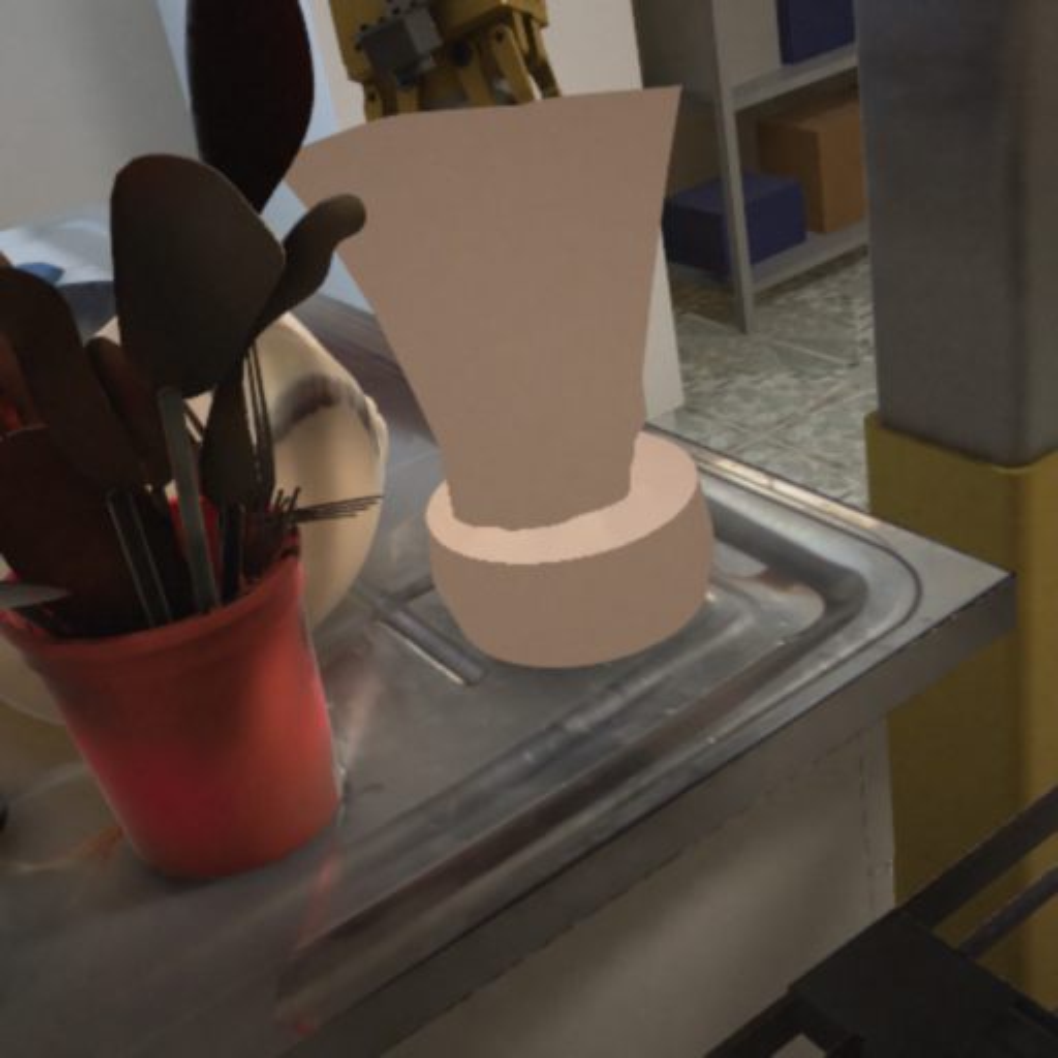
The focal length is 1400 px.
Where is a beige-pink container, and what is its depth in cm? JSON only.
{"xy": [552, 201], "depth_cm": 52.8}
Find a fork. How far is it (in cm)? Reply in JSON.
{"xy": [265, 554], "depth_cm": 50.0}
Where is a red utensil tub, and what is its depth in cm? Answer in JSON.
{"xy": [242, 790], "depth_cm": 52.2}
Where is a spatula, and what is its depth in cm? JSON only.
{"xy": [170, 265], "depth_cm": 39.7}
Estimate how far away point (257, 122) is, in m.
0.465
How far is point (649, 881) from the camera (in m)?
0.581
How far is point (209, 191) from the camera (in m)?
0.383
